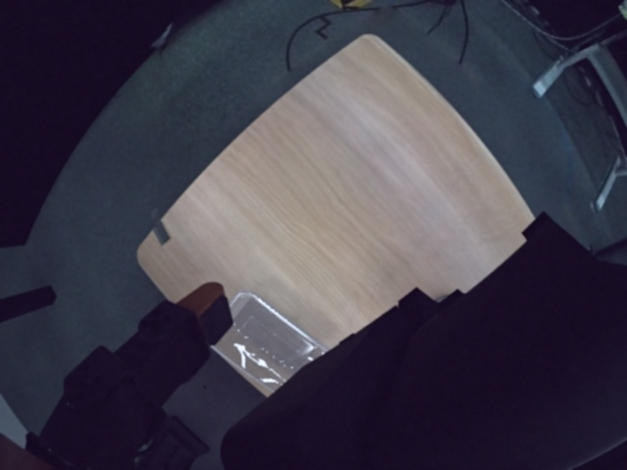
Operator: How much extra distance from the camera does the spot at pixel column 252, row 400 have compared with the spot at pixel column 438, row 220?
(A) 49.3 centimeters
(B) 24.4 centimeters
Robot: B
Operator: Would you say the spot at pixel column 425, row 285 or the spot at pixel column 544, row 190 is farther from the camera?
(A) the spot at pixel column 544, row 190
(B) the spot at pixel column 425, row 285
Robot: A
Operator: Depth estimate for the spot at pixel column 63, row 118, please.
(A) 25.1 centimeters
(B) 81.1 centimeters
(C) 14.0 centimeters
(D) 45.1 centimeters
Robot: B
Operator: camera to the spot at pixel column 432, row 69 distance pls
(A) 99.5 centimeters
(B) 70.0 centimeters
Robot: A
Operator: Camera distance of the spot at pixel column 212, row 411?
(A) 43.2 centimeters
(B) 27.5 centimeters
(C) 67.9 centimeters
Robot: C
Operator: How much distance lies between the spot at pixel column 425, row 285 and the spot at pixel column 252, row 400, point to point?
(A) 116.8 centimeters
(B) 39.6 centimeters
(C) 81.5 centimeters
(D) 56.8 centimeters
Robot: D
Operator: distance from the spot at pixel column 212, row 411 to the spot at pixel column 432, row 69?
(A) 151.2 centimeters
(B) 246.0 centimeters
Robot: A
